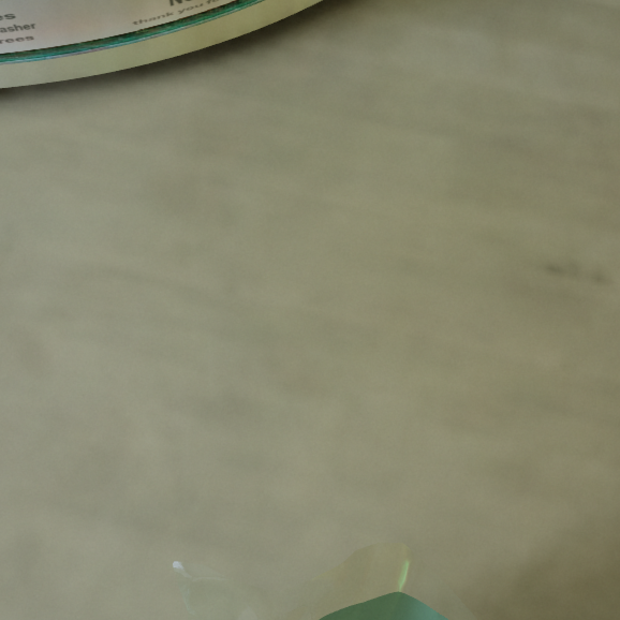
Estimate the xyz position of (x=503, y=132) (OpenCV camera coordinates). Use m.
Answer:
(0.062, -0.057, 0.238)

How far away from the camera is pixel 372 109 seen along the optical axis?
0.24m

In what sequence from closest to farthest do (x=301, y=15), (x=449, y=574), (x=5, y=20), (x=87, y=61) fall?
(x=449, y=574) < (x=5, y=20) < (x=87, y=61) < (x=301, y=15)

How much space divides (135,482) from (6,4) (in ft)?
0.43

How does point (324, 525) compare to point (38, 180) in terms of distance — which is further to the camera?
point (38, 180)

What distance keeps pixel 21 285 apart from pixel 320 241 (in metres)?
0.09

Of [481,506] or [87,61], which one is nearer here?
[481,506]

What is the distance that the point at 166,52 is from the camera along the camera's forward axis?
23.5cm

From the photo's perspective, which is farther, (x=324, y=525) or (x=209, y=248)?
(x=209, y=248)

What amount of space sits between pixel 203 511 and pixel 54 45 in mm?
141

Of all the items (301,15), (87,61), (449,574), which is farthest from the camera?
(301,15)

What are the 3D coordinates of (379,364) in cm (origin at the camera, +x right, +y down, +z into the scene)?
(1.9, 1.5, 20.7)

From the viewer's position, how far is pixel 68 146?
0.23m

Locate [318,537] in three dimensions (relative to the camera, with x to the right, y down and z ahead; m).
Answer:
(0.002, 0.058, 0.188)

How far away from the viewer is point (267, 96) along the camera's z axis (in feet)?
0.80

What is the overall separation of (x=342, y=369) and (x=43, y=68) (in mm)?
130

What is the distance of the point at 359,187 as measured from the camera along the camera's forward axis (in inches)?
9.04

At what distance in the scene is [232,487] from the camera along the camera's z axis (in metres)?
0.19

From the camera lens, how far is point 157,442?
0.20 m

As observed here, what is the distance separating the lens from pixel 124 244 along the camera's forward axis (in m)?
0.22

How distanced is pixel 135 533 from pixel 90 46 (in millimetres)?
142

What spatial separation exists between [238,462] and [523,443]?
0.251 feet

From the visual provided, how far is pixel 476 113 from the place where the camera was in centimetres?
24.1
